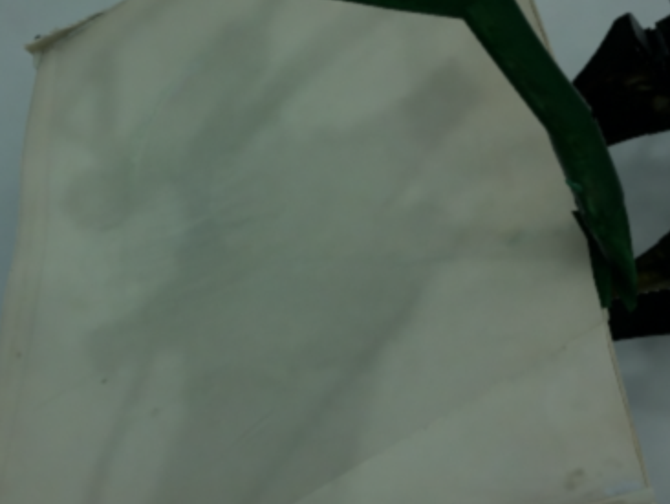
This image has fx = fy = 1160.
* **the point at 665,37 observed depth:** 47.3 centimetres
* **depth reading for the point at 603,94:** 47.5 centimetres
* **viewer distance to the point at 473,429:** 33.0 centimetres
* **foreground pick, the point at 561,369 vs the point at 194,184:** The point at 561,369
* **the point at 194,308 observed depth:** 43.1 centimetres
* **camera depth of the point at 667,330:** 42.6 centimetres
